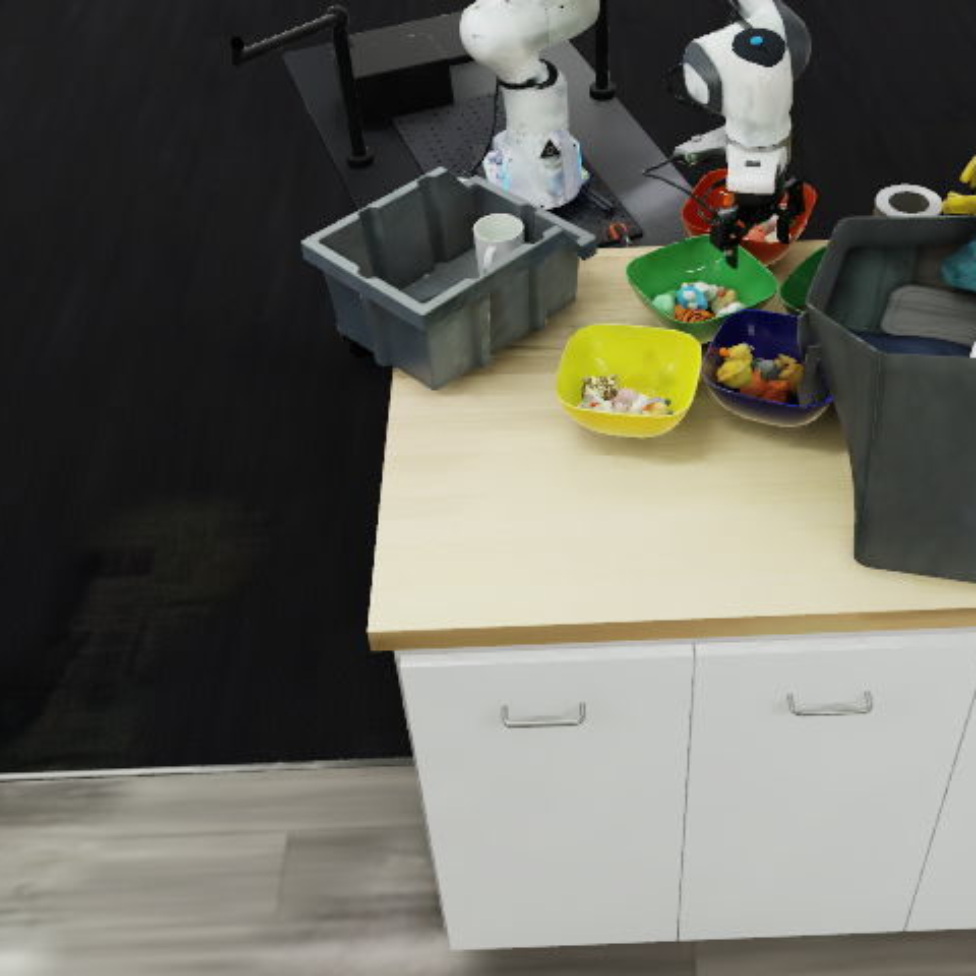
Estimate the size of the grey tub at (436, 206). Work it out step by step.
Real size ~ 37.8 cm
Edge pixels: (341, 331), (556, 216)
Size in pixels = sqrt((556 - 341)**2 + (331 - 216)**2) = 244 px
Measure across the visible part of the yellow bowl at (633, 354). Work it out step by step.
Real size ~ 19.7 cm
Edge pixels: (557, 371), (695, 388)
Size in pixels = sqrt((695 - 557)**2 + (388 - 371)**2) = 139 px
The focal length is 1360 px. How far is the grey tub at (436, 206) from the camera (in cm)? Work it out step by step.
Depth = focal length * real size / size in pixels = 1360 * 37.8 / 244 = 210.7 cm
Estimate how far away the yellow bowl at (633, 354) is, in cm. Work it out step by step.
Depth = focal length * real size / size in pixels = 1360 * 19.7 / 139 = 192.7 cm
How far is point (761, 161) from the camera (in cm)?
182.0
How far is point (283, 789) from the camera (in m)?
2.56
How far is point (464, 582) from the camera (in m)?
1.74
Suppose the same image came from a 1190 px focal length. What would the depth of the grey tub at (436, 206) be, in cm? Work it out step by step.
Depth = focal length * real size / size in pixels = 1190 * 37.8 / 244 = 184.4 cm
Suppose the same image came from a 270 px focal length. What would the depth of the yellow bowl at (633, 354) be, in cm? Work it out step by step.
Depth = focal length * real size / size in pixels = 270 * 19.7 / 139 = 38.3 cm
